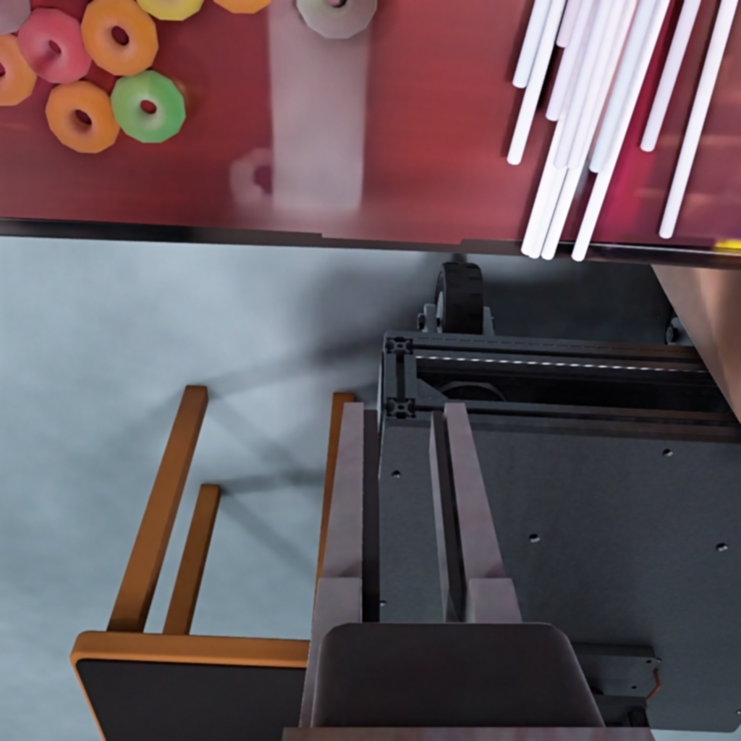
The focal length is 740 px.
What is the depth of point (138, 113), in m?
0.180
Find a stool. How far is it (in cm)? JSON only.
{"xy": [109, 671], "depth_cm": 75.6}
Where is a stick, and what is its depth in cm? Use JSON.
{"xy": [692, 130], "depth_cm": 18.2}
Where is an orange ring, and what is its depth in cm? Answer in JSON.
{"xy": [103, 19], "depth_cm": 16.5}
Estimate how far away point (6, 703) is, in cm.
176.1
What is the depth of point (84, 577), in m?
1.423
